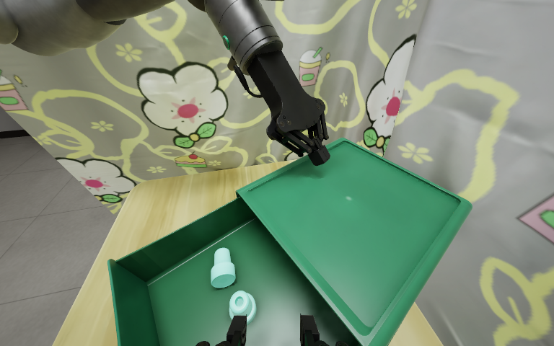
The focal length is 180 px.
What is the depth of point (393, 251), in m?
0.170
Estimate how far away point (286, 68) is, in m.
0.216
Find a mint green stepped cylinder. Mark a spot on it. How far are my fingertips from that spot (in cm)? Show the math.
Where the fingertips would meet: pixel (273, 325), depth ≈ 12.3 cm
Mint green stepped cylinder: pixel (226, 276), depth ≈ 19.9 cm
Ahead = object depth − fingertip depth = 19.9 − 12.3 = 7.6 cm
Right of the fingertips ≈ -5.3 cm
Down from the fingertips ≈ 1.0 cm
Straight-line distance = √(ahead² + right² + down²) = √(7.6² + (-5.3)² + 1.0²) = 9.3 cm
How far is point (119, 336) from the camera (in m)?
0.127
